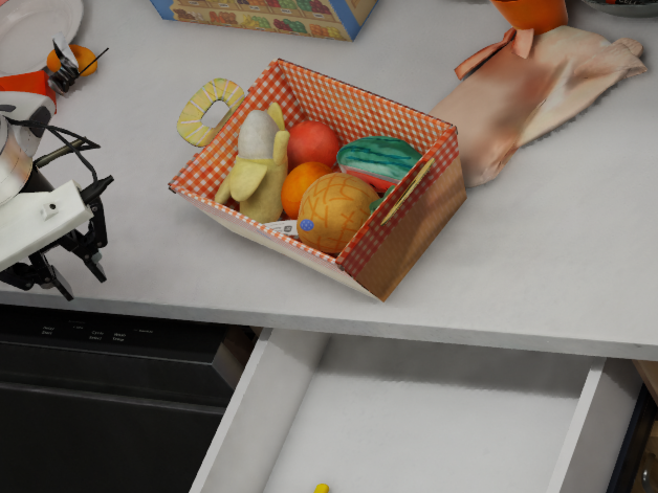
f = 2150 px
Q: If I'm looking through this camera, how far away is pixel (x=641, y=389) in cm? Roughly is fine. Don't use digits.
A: Two hundred seven centimetres
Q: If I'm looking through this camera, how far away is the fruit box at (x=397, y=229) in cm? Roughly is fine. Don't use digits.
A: Two hundred four centimetres
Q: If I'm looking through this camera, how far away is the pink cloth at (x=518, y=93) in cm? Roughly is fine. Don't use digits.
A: Two hundred fifteen centimetres
